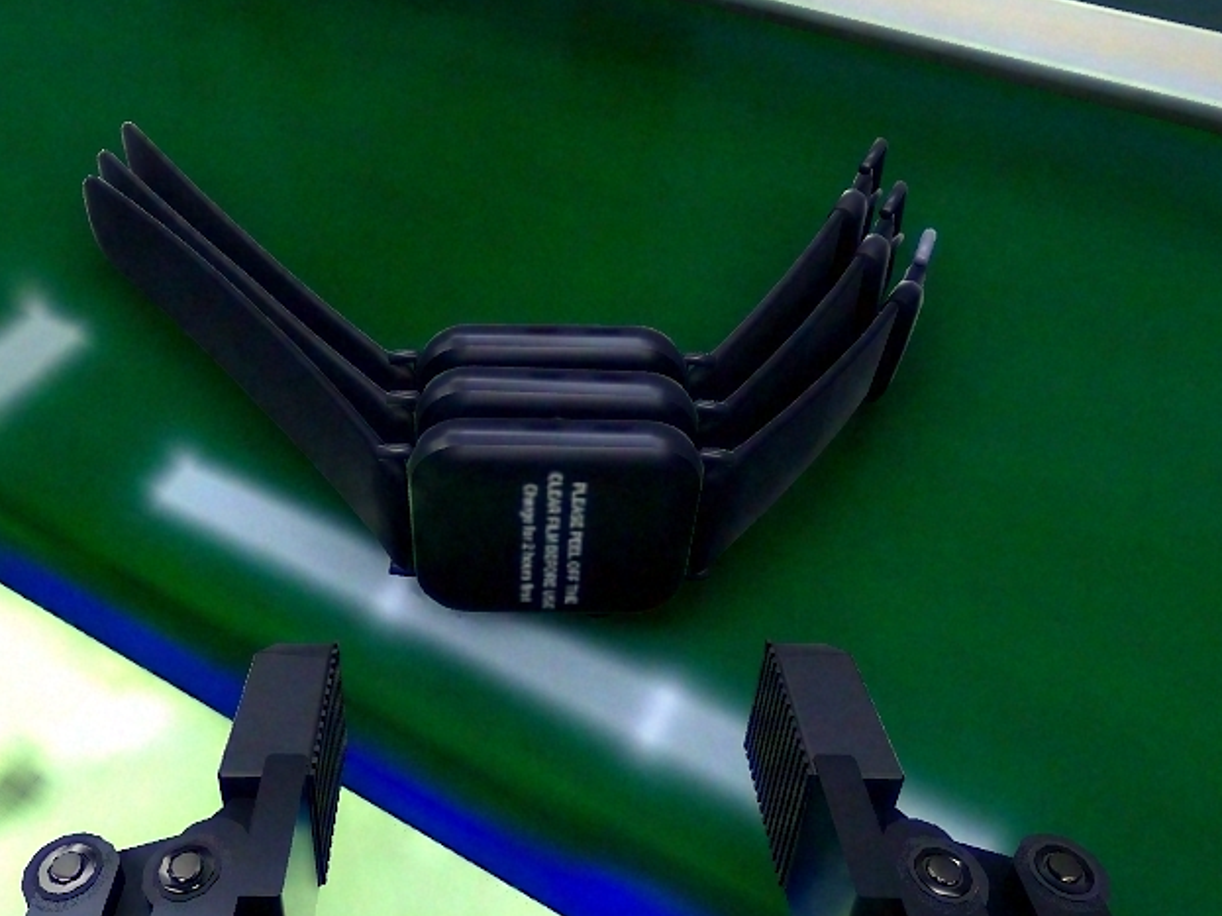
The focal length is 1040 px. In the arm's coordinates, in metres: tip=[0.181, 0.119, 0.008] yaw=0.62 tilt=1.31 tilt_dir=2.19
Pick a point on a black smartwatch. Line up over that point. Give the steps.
Black smartwatch: pixel (630, 499)
Where the gripper would land: (537, 828)
Error right in the picture ≈ 0.014 m
Error up in the picture ≈ 0.035 m
Picture right, in the arm's axes = (cos(yaw), sin(yaw)) = (cos(0.62), sin(0.62)) = (0.814, 0.581)
Picture up, in the arm's axes = (-sin(yaw), cos(yaw)) = (-0.581, 0.814)
Move = error right * picture right + error up * picture up = 0.014 * (0.814, 0.581) + 0.035 * (-0.581, 0.814) = (-0.009, 0.037) m
Target = tip + move = (0.181, 0.119) + (-0.009, 0.037) = (0.172, 0.156) m
Distance to move = sqrt((-0.009)^2 + 0.037^2) = 0.038 m
Lined up before moving (within 0.02 m)? 0.038 >= 0.02, so no
